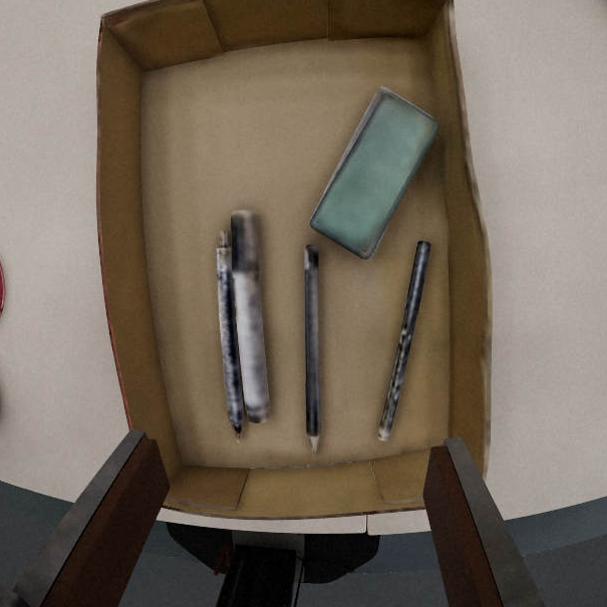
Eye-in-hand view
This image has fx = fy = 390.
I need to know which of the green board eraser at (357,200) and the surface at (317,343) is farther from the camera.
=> The surface at (317,343)
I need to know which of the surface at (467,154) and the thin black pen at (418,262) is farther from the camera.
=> The thin black pen at (418,262)
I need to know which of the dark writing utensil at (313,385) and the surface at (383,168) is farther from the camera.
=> The dark writing utensil at (313,385)
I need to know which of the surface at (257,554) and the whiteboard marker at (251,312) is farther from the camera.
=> The surface at (257,554)
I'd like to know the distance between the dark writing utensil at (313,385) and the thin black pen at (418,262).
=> 11.2 centimetres
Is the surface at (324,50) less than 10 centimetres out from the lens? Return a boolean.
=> False
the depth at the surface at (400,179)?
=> 22.5 centimetres
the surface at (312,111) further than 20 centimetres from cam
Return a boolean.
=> True
